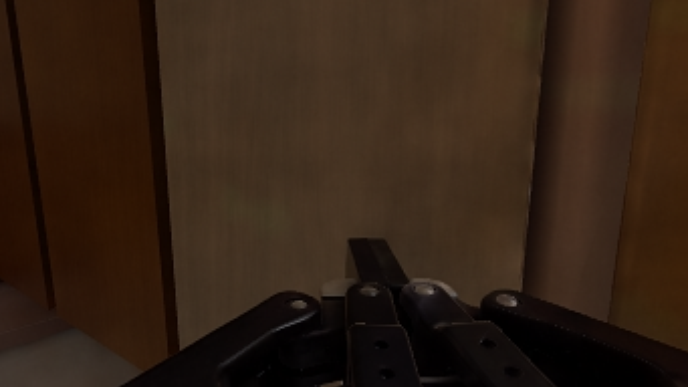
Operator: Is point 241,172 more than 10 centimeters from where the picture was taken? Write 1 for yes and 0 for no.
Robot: 1
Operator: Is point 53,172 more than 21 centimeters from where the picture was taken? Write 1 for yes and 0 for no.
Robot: 1
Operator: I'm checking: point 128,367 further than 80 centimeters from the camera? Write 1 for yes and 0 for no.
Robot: 0
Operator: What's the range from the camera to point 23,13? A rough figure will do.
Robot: The estimated depth of point 23,13 from the camera is 40 centimeters.
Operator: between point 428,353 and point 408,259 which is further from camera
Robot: Between point 408,259 and point 428,353, the one that lies farther from the camera is point 408,259.
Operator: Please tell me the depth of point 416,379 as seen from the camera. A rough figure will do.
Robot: Along the camera's viewing axis, point 416,379 is 9 centimeters out.
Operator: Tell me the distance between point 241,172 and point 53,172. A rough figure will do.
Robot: Between point 241,172 and point 53,172, the distance is 26 centimeters.
